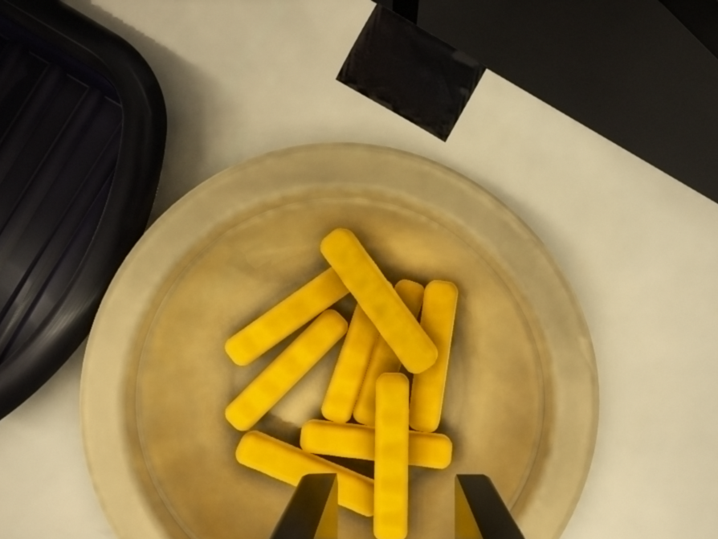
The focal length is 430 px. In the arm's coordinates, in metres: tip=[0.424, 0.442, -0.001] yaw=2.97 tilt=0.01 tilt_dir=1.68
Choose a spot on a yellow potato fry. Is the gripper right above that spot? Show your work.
Yellow potato fry: pixel (390, 478)
Where the gripper would land: (390, 444)
Offset right in the picture ≈ 0.000 m
Offset up in the picture ≈ -0.011 m
Picture right, in the arm's axes = (cos(yaw), sin(yaw)) = (cos(2.97), sin(2.97)) = (-0.985, 0.171)
Picture up, in the arm's axes = (-sin(yaw), cos(yaw)) = (-0.171, -0.985)
Move = offset right × picture right + offset up × picture up = 0.000 × (-0.985, 0.171) + (-0.011) × (-0.171, -0.985) = (0.002, 0.011) m
Goal = tip + move = (0.424, 0.442) + (0.002, 0.011) = (0.426, 0.453) m
Distance to move = √(0.002² + 0.011²) = 0.011 m
Lined up (within 0.02 m)? 0.011 < 0.02, so yes
